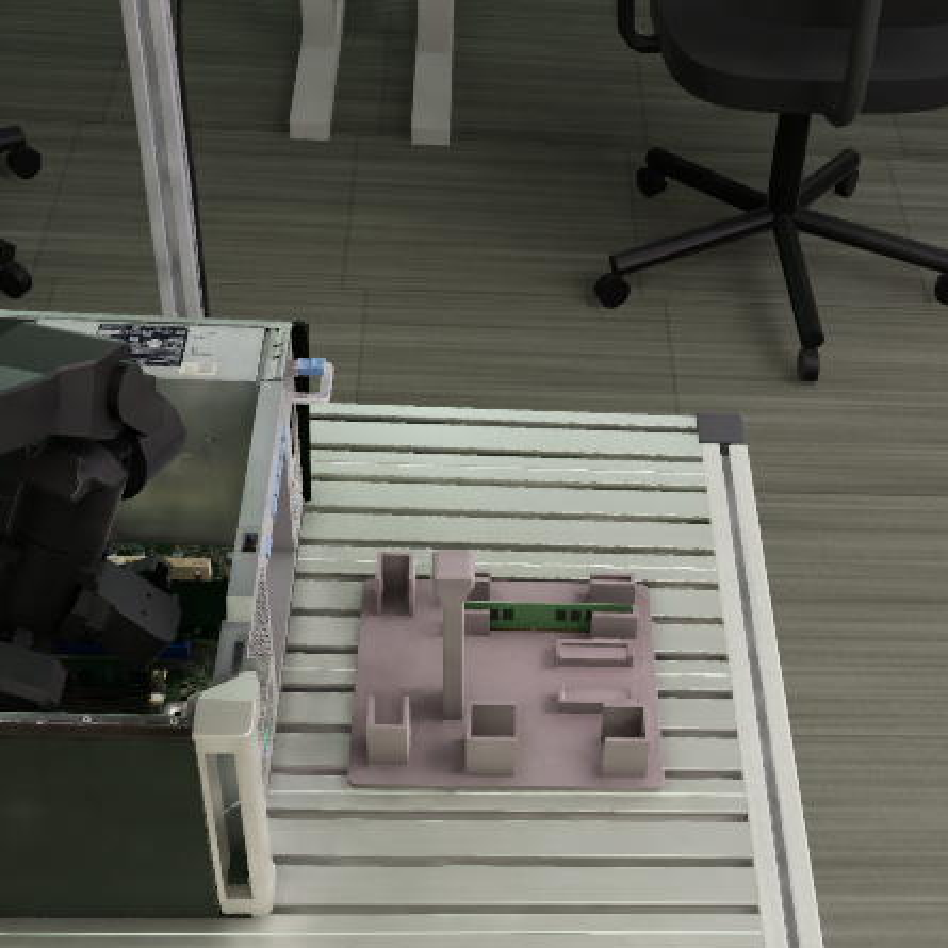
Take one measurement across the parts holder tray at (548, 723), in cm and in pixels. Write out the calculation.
Physical size ≈ 21.9 cm
Opposite edges: (356, 669), (655, 669)
Size in pixels = 655 - 356 = 299 px
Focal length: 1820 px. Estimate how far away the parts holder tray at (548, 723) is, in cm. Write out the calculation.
Depth = focal length · physical size / size in pixels = 1820 · 21.9 / 299 = 133.3 cm
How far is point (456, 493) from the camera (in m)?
1.479
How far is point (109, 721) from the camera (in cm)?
104.7
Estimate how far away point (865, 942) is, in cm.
218.4
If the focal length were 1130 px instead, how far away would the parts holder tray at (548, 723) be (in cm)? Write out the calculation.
Depth = focal length · physical size / size in pixels = 1130 · 21.9 / 299 = 82.8 cm
